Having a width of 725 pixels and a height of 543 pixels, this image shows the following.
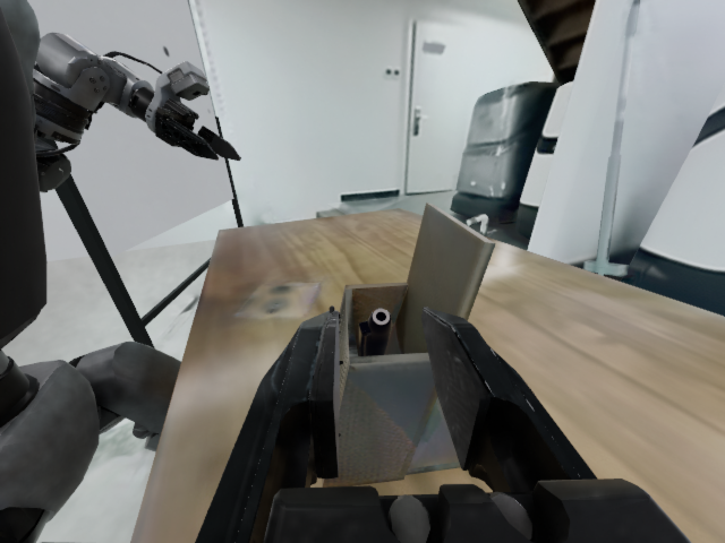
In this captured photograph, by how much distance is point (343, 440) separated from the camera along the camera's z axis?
142 mm

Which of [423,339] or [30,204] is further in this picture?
[30,204]

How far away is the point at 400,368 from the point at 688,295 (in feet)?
4.261

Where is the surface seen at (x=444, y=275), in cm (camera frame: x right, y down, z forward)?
(4.3, 0.2, 13.0)

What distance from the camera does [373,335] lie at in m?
0.106

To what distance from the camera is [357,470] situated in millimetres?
152

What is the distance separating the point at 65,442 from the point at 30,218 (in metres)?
0.192

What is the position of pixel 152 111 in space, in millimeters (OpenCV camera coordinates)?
(-310, -237, 371)

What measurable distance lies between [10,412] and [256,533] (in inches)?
12.48

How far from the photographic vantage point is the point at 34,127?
0.975ft

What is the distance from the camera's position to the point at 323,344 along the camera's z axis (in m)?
0.066

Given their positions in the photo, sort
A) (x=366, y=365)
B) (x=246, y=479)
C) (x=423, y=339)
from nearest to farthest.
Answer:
(x=246, y=479)
(x=366, y=365)
(x=423, y=339)

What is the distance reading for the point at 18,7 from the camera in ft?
0.697

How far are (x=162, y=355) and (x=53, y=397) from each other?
0.154 metres

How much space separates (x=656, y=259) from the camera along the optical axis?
906 millimetres

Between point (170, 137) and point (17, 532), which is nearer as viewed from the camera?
point (17, 532)

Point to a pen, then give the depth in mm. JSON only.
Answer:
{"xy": [378, 333], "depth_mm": 103}

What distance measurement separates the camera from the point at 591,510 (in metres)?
0.021
